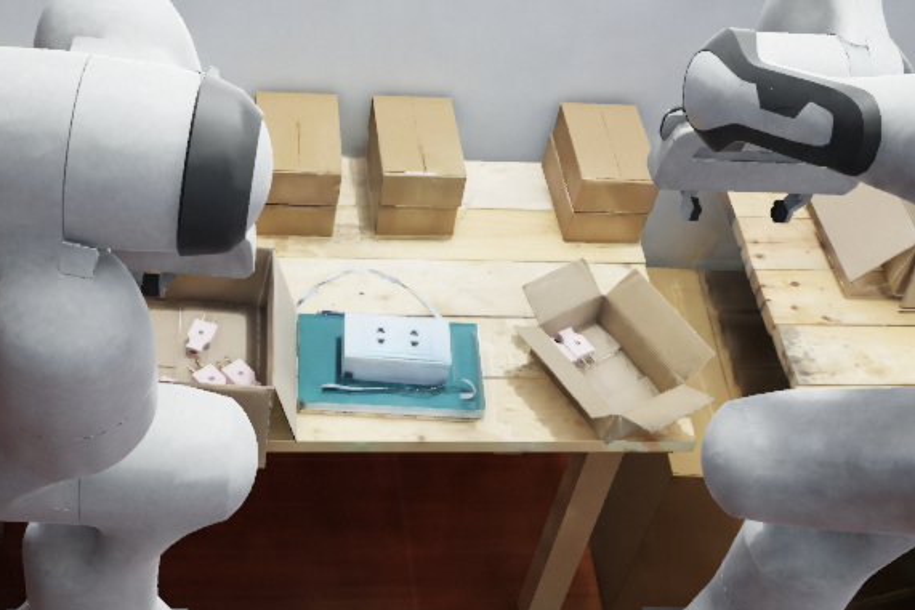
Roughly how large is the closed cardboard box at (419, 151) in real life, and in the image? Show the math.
Real size ≈ 11.0 cm
Edges: (371, 151), (461, 151)
Apparent size = 461 - 371 = 90 px
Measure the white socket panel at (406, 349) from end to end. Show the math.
Real size ≈ 12.0 cm
Edges: (341, 345), (449, 353)
Apparent size = √((449 - 341)² + (353 - 345)²) = 108 px
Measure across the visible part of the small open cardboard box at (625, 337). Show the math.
Real size ≈ 15.9 cm
Edges: (561, 392), (668, 302)
Apparent size = √((668 - 561)² + (392 - 302)²) = 140 px
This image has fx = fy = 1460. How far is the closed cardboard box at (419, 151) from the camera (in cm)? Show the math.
Depth = focal length × real size / apparent size = 1460 × 11.0 / 90 = 178.4 cm
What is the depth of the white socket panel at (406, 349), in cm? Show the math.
Depth = focal length × real size / apparent size = 1460 × 12.0 / 108 = 162.2 cm
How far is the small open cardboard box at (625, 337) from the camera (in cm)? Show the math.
Depth = focal length × real size / apparent size = 1460 × 15.9 / 140 = 165.8 cm
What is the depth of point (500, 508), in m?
2.23
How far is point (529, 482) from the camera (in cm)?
226.8
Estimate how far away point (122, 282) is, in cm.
84.6
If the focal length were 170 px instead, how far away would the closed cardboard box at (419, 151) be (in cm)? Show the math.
Depth = focal length × real size / apparent size = 170 × 11.0 / 90 = 20.8 cm
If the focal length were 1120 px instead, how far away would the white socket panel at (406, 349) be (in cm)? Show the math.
Depth = focal length × real size / apparent size = 1120 × 12.0 / 108 = 124.4 cm
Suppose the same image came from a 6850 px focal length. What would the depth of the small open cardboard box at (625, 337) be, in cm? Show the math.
Depth = focal length × real size / apparent size = 6850 × 15.9 / 140 = 778.0 cm
